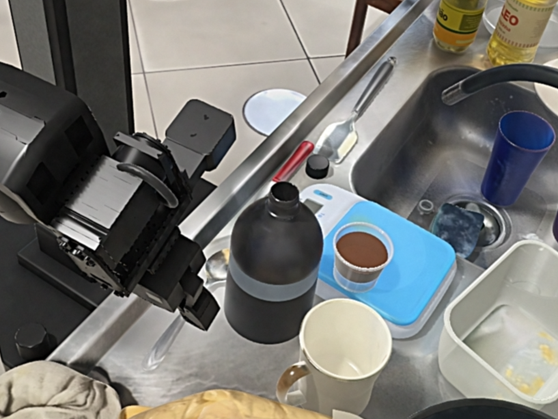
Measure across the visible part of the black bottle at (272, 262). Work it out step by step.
True size ≈ 8.8 cm
Opposite edges: (228, 257), (318, 268)
Apparent size = sqrt((318 - 228)^2 + (268 - 257)^2) = 91 px
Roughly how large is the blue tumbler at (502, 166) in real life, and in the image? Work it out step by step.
True size ≈ 15.1 cm
Opposite edges: (483, 196), (537, 115)
Apparent size = sqrt((537 - 483)^2 + (196 - 115)^2) = 97 px
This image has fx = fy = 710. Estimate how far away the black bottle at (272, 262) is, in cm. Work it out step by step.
Depth = focal length * true size / apparent size = 710 * 8.8 / 91 = 68.7 cm
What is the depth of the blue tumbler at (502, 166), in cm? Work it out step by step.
Depth = focal length * true size / apparent size = 710 * 15.1 / 97 = 110.5 cm
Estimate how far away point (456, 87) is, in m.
0.85
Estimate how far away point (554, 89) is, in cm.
110.1
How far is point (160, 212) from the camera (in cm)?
58.2
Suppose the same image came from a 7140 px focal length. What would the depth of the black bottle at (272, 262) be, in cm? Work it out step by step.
Depth = focal length * true size / apparent size = 7140 * 8.8 / 91 = 690.5 cm
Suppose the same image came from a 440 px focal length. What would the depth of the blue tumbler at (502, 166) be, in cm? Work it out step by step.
Depth = focal length * true size / apparent size = 440 * 15.1 / 97 = 68.5 cm
